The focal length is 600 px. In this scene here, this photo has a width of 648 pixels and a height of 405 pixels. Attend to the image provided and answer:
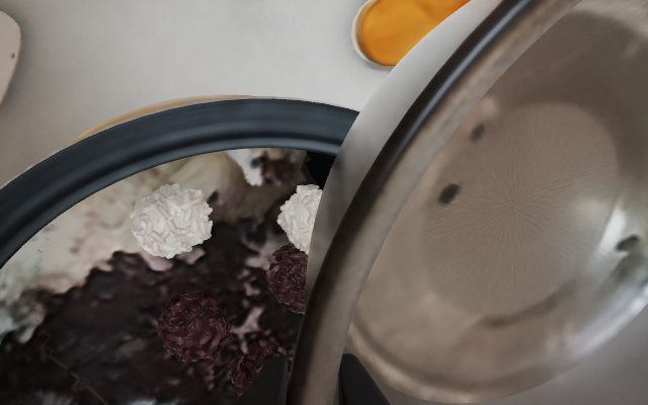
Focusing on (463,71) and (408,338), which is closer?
(463,71)

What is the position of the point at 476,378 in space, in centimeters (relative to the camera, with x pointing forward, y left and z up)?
(19.3, -4.9, -5.7)

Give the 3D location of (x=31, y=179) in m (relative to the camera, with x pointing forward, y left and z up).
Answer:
(0.162, 0.079, 0.006)

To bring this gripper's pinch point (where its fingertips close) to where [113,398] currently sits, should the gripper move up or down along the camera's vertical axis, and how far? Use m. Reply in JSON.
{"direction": "down", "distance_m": 0.072}

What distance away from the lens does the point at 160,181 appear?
11.56 inches

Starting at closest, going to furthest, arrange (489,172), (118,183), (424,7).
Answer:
(489,172) < (118,183) < (424,7)

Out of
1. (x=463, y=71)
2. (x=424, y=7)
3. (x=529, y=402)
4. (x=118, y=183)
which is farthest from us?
(x=424, y=7)

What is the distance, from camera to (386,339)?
0.177 m

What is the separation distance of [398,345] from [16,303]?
0.634 feet

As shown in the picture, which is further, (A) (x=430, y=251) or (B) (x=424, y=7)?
(B) (x=424, y=7)

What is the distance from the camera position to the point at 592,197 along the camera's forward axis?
0.609ft

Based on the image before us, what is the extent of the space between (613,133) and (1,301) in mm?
255

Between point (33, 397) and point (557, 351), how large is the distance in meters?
0.237

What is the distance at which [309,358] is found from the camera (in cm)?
8.5

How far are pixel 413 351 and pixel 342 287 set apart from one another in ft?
0.361

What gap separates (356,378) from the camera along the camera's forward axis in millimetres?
96

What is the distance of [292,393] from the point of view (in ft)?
0.288

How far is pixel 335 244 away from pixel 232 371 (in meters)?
0.258

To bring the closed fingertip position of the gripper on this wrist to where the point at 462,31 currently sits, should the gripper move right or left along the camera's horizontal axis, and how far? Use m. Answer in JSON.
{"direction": "right", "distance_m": 0.025}

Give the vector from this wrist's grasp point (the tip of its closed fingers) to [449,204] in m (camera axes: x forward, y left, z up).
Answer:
(0.056, -0.037, 0.033)

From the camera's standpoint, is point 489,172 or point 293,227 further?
point 293,227

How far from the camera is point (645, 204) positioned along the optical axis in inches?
7.56

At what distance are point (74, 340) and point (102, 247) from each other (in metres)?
0.053

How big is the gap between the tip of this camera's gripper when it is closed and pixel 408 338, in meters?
0.075

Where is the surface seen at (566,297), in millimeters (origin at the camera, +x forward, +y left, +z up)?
(200, -81, -32)

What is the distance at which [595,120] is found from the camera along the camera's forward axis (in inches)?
6.84

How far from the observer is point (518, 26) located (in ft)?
0.245
